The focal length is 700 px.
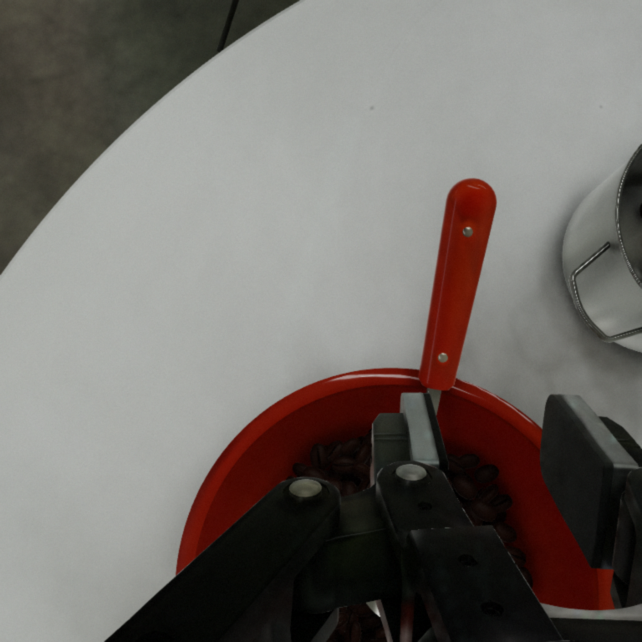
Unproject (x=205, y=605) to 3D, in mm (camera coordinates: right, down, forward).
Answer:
(-15, 36, 89)

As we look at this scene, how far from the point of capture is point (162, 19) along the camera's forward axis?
1157mm

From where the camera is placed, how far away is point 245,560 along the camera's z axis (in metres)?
0.098

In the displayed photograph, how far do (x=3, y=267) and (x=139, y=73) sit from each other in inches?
15.07

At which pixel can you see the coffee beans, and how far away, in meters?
(498, 500), 0.290 meters

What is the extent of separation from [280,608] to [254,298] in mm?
239

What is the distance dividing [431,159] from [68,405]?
20.9 cm

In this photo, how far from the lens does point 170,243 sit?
1.099 feet

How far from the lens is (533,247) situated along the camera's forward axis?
1.098 ft

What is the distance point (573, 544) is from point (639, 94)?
8.73 inches

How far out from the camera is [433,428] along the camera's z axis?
0.462ft

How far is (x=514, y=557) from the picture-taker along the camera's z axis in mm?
286

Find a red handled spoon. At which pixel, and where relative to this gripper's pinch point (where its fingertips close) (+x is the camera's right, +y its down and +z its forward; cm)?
(464, 245), offset (1.2, -5.3, 8.3)

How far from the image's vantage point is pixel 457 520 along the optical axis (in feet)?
0.351

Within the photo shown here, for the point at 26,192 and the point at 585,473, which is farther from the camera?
the point at 26,192

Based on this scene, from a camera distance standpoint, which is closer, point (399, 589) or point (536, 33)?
point (399, 589)

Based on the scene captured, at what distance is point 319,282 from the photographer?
0.332 meters

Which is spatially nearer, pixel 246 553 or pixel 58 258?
pixel 246 553

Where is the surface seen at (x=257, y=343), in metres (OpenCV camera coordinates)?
(-0.030, 0.010, 0.328)
